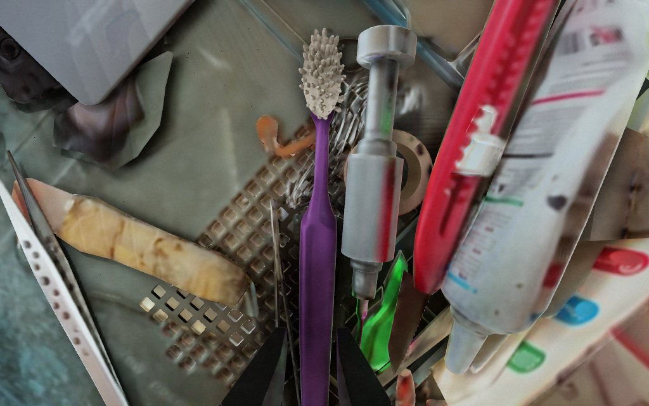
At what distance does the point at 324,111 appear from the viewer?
0.110 metres

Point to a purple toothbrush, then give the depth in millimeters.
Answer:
(319,259), 116 millimeters

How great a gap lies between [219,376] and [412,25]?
164mm

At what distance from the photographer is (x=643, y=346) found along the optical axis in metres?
0.090

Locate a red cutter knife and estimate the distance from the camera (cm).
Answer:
(491, 83), 9.6 cm

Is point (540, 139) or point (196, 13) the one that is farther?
point (196, 13)

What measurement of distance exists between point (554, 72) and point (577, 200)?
0.138 feet

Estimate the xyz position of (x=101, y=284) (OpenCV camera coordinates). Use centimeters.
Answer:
(-9.6, 3.5, 13.1)

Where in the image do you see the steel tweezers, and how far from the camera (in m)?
(65,302), 0.122 m

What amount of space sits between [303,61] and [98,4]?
0.257ft

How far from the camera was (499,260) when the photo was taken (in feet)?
0.293

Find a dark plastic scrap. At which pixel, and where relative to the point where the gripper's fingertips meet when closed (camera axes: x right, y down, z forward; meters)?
(137, 114), offset (-0.069, -0.085, 0.005)

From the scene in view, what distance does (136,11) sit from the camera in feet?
0.370

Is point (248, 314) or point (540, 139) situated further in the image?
point (248, 314)

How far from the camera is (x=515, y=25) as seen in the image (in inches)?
3.70

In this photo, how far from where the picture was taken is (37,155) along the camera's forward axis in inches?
4.95

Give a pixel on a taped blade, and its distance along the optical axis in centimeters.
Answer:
(86, 229), 12.3 centimeters

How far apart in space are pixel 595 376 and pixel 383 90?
107 millimetres

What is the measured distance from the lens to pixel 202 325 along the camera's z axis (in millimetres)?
134

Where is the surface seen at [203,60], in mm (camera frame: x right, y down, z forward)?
(-49, -57, 122)

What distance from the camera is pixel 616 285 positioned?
100mm

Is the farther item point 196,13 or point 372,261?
point 196,13
